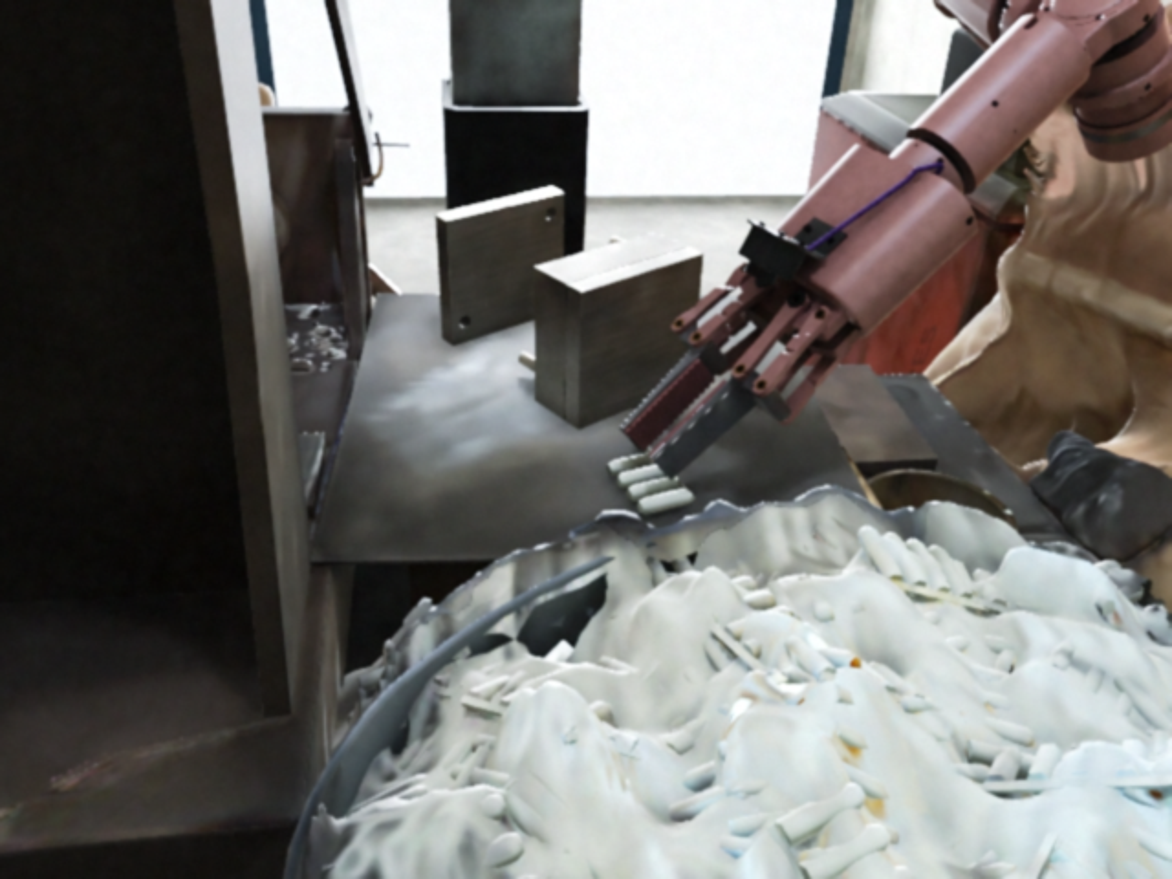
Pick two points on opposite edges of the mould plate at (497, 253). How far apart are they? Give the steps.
Real size ~ 9.3 cm
Edge pixels: (498, 199), (506, 329)
Size in pixels = sqrt((506 - 498)**2 + (329 - 199)**2) = 130 px
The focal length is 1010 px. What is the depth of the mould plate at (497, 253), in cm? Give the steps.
Distance from the camera = focal length * real size / size in pixels = 1010 * 9.3 / 130 = 72.3 cm
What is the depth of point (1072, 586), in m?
0.42
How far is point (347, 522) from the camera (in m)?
0.53
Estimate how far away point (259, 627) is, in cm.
40.5
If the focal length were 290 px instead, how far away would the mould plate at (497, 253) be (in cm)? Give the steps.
Distance from the camera = focal length * real size / size in pixels = 290 * 9.3 / 130 = 20.7 cm
